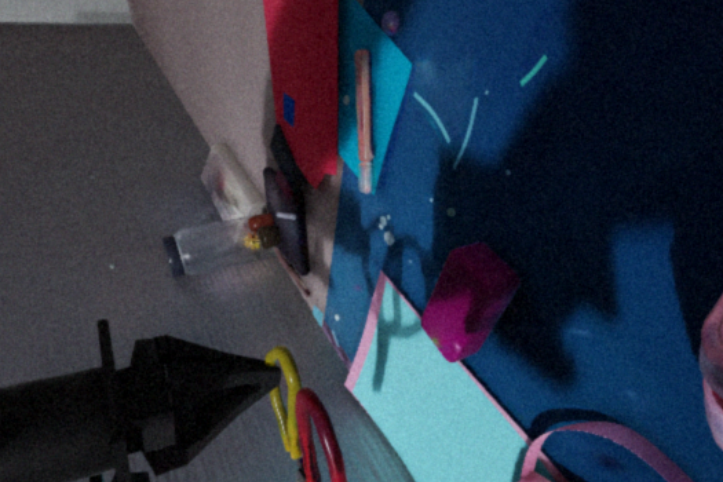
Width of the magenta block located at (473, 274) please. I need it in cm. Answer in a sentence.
Width-wise, the magenta block located at (473, 274) comes in at 5.0 cm.
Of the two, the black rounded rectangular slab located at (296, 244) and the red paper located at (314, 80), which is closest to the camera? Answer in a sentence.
In this photo, of the black rounded rectangular slab located at (296, 244) and the red paper located at (314, 80), the one closer to the camera is the red paper.
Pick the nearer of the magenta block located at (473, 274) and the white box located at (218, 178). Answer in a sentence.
Of the magenta block located at (473, 274) and the white box located at (218, 178), the camera is closer to the magenta block.
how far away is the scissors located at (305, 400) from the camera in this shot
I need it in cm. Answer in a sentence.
The distance from the camera to the scissors located at (305, 400) is 20.6 cm.
